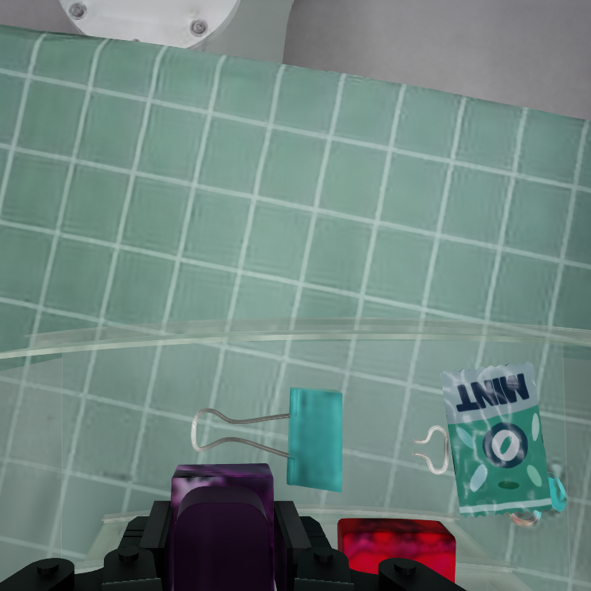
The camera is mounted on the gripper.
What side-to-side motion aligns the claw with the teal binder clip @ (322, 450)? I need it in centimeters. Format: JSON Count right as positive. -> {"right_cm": 3.5}
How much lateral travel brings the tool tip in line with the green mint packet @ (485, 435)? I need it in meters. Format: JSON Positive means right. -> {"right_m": 0.093}
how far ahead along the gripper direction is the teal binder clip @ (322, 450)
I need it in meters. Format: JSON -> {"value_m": 0.021}
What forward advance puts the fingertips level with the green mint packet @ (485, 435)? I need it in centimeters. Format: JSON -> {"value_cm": 2.1}
